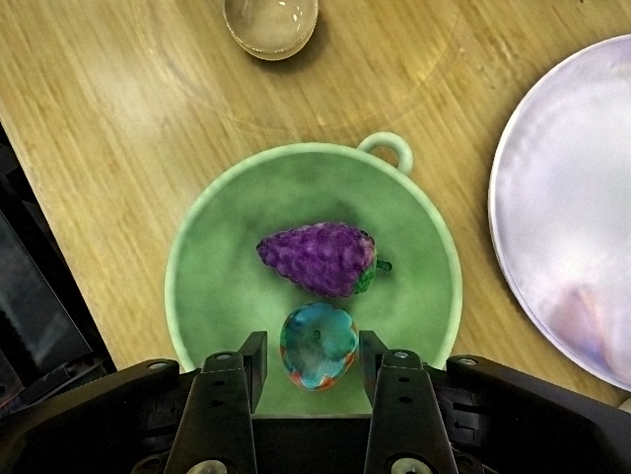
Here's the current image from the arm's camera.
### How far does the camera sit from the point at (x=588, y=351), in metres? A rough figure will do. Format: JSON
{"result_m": 0.19}

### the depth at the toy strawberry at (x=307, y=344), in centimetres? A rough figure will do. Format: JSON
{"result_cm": 14}

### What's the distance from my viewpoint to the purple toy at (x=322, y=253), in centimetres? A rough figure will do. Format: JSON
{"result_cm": 15}

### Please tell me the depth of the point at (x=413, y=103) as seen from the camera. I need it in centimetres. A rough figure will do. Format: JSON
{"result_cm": 20}

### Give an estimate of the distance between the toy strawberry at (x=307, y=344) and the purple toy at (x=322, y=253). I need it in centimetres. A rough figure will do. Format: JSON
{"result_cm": 5}

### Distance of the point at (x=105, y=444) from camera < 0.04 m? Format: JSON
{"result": false}

